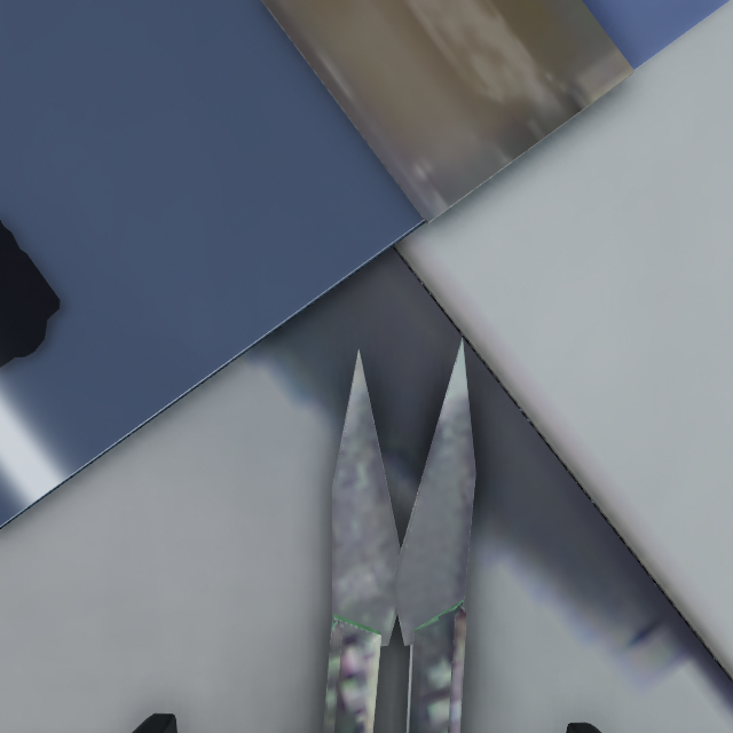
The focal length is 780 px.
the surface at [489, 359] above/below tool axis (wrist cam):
44 millimetres up
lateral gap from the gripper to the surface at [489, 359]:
18 millimetres to the right
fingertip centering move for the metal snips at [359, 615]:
2 millimetres to the left, 12 millimetres up
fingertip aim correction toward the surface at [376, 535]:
1 millimetre to the right, 22 millimetres up
